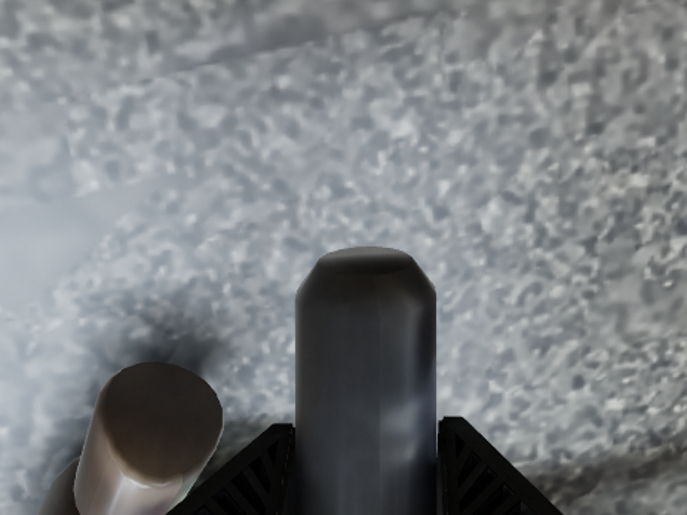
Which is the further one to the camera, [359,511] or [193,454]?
[193,454]

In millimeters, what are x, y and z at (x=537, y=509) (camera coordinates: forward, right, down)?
(125, 23, 30)

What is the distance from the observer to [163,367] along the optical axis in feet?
0.712

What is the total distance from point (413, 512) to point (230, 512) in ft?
0.074

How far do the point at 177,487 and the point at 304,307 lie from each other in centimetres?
8.8

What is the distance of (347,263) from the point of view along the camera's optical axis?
130 millimetres

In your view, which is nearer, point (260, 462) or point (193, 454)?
point (260, 462)

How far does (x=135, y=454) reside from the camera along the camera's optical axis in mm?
201

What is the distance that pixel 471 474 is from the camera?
0.429ft

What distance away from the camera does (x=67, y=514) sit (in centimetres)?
21.1

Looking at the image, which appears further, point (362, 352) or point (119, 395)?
point (119, 395)

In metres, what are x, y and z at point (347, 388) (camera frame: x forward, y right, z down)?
(0.127, 0.001, 0.016)

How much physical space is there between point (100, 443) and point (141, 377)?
16mm

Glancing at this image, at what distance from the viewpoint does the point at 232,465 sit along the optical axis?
0.135m

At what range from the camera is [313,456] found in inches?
5.23

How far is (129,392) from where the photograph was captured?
0.208 m

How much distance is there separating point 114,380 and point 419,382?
0.096 meters
